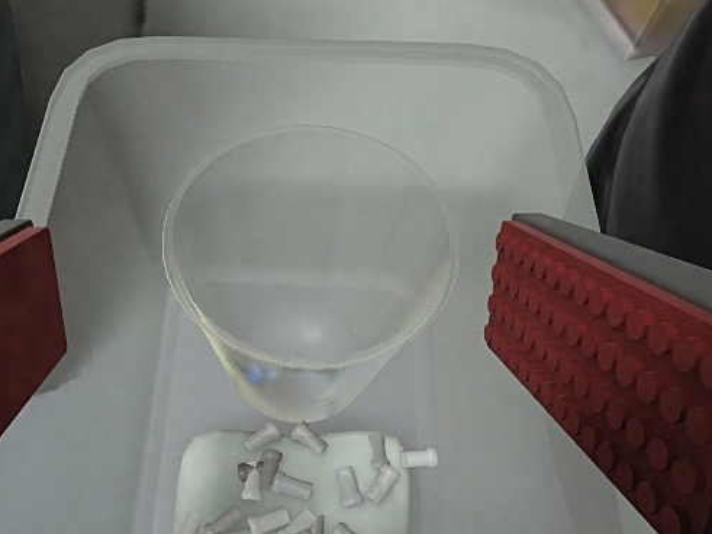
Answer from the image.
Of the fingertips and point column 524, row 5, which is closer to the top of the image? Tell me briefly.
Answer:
Point column 524, row 5 is closer to the top edge than the fingertips.
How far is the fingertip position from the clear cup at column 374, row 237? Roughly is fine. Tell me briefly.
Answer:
I estimate 7cm.
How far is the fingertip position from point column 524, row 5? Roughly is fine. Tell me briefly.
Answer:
I estimate 24cm.
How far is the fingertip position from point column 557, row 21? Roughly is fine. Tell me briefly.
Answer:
I estimate 24cm.
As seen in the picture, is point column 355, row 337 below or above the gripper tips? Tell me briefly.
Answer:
In the picture, point column 355, row 337 is below the gripper tips.
